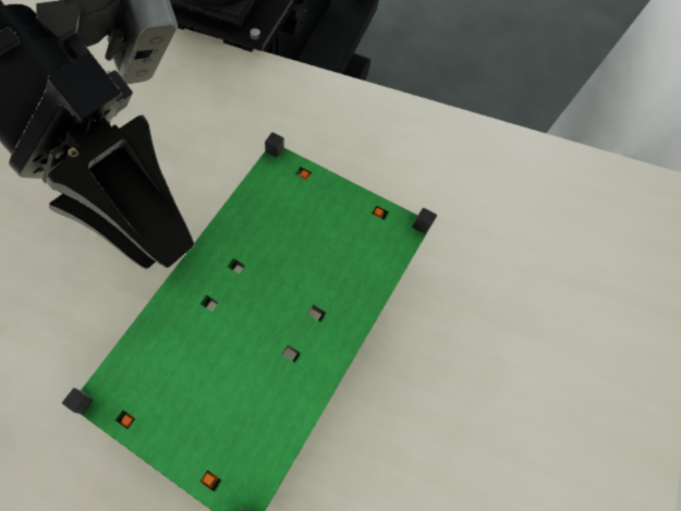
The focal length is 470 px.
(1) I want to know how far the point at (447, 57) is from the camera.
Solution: Along the camera's viewing axis, the point at (447, 57) is 59.9in out.
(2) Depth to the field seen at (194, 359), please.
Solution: The range from the camera to the field seen at (194, 359) is 9.9in.
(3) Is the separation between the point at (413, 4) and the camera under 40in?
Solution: no
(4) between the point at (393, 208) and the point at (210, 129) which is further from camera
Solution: Given the point at (393, 208) and the point at (210, 129), the farther one from the lens is the point at (210, 129).
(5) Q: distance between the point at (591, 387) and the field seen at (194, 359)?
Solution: As the crow flies, the point at (591, 387) to the field seen at (194, 359) is 10.4in.
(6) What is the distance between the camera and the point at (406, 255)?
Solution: Measured from the camera, the point at (406, 255) is 11.6in away.
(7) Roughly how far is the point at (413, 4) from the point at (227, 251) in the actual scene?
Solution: Measured point to point, the point at (413, 4) and the point at (227, 251) are 61.7in apart.
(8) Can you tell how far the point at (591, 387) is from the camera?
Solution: The point at (591, 387) is at a depth of 13.4in.
